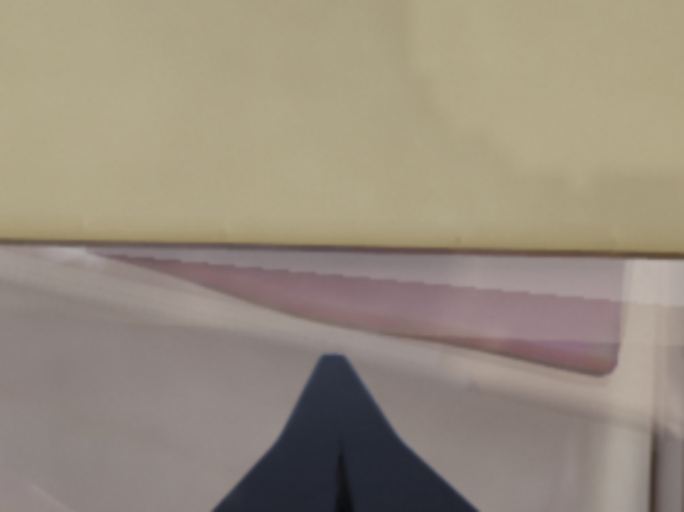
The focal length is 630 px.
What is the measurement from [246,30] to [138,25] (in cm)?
4.2

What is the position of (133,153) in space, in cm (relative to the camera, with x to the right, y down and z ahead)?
(-7.5, -3.7, 22.0)

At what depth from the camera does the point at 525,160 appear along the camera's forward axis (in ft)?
0.731

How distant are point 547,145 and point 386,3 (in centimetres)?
7.9

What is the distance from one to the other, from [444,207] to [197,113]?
9.4 centimetres

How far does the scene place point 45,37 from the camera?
0.226 m

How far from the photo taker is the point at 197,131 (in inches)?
8.72

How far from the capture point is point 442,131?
8.82 inches

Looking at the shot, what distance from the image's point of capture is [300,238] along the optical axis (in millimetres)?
217

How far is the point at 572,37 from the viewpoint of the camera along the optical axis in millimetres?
231

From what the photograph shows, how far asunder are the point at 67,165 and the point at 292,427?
173 millimetres

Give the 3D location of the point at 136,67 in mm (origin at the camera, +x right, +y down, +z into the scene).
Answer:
(-77, -70, 225)

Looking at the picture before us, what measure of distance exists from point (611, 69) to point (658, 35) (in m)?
0.022

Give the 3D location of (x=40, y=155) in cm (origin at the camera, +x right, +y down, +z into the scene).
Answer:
(-11.0, -3.6, 21.8)

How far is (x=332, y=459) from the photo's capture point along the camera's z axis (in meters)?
0.074

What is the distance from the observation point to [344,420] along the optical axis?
3.34 inches

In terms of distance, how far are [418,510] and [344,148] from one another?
170mm

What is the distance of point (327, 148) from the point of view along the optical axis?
0.222 metres
